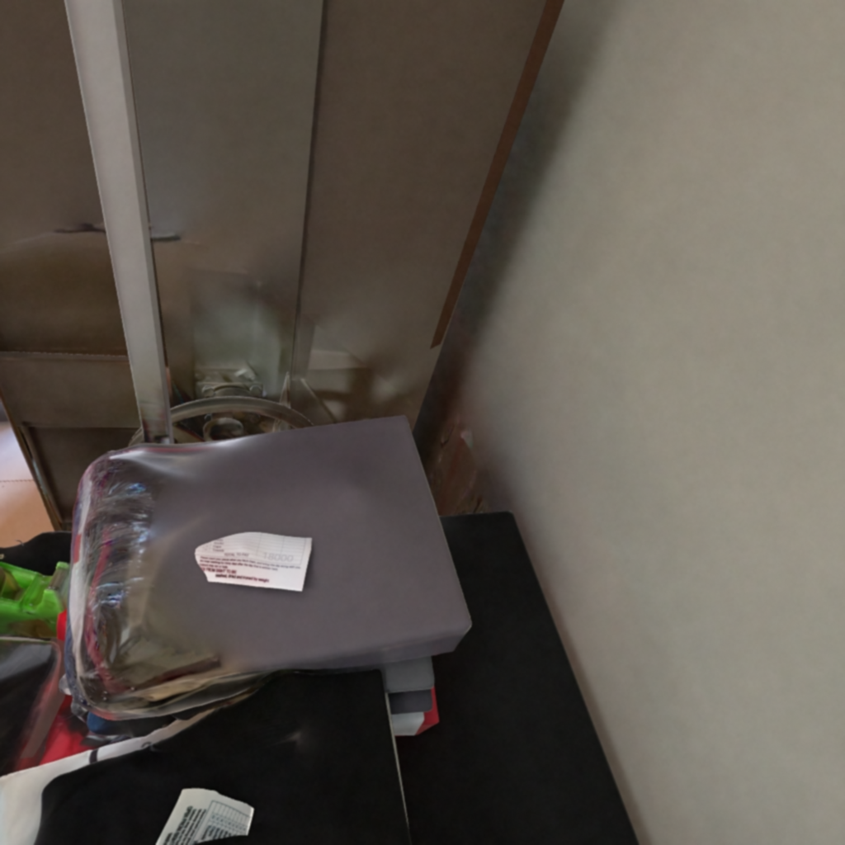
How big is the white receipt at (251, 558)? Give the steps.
True span ≈ 9.9 cm
Opposite edges: (195, 552), (306, 564)
Apparent span = √((306 − 195)² + (564 − 552)²) = 112 px
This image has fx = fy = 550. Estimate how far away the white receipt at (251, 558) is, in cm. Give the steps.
Depth = focal length × true span ÷ apparent span = 550 × 9.9 ÷ 112 = 48.6 cm
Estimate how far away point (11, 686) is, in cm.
56.2
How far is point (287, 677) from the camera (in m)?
0.547
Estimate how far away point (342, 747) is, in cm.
50.7
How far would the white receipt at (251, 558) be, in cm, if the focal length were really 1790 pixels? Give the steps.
Depth = focal length × true span ÷ apparent span = 1790 × 9.9 ÷ 112 = 158.2 cm
